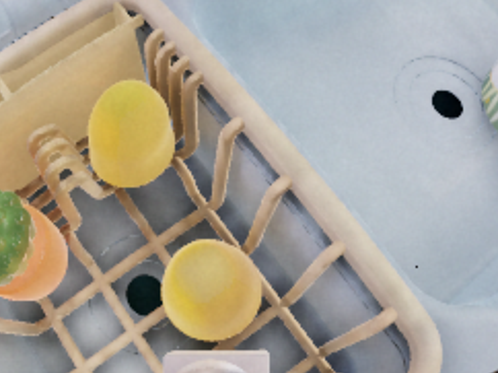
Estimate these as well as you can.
Check whether the yellow toy food @ (231, 285) measures more than 8.8 centimeters from side to side. Return a boolean. false
The yellow dish rack @ (3, 106) to the yellow toy food @ (231, 285), how far in cm? Answer in a sentence. The straight-line distance between the yellow dish rack @ (3, 106) and the yellow toy food @ (231, 285) is 10.3 centimeters.
